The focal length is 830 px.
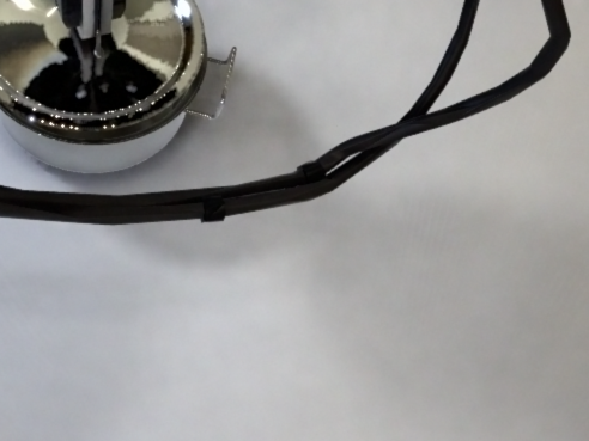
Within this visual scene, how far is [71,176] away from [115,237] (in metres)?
0.036

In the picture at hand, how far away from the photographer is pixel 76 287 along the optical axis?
0.341m

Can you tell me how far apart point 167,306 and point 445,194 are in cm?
14.5

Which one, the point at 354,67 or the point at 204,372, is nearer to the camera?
the point at 204,372

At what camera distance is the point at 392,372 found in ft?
1.169

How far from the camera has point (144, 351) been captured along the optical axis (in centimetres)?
33.6

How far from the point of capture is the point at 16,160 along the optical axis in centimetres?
35.9

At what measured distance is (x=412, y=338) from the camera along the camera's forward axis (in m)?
0.365

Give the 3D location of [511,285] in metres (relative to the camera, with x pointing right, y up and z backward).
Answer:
(0.098, -0.028, -0.387)

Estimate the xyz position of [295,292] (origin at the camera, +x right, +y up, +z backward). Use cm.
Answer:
(0.0, -3.1, -36.2)

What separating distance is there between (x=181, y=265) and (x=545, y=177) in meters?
0.187

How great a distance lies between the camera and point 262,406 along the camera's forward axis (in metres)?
0.338

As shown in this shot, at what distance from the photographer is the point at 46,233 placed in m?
0.348

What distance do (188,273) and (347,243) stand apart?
0.074 m

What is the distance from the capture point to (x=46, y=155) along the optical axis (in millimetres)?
349

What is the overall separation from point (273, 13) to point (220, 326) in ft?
0.568

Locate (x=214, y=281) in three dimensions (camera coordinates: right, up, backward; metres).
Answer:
(-0.034, -0.026, -0.356)

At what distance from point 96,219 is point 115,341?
0.422 feet

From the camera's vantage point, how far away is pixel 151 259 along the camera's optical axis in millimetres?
354
